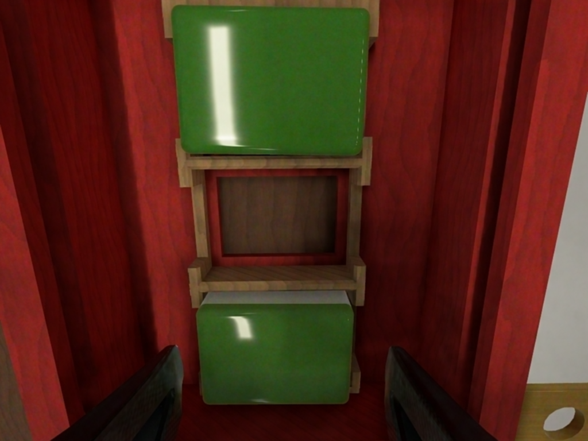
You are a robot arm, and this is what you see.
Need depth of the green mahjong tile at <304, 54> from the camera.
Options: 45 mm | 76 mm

76 mm

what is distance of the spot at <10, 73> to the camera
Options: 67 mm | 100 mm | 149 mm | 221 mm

67 mm

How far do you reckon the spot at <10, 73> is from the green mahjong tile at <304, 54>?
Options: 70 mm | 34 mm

70 mm

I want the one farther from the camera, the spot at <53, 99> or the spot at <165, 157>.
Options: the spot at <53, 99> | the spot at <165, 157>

the spot at <165, 157>

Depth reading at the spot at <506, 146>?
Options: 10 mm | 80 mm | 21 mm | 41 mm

80 mm

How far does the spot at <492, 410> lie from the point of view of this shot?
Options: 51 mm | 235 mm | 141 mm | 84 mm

84 mm

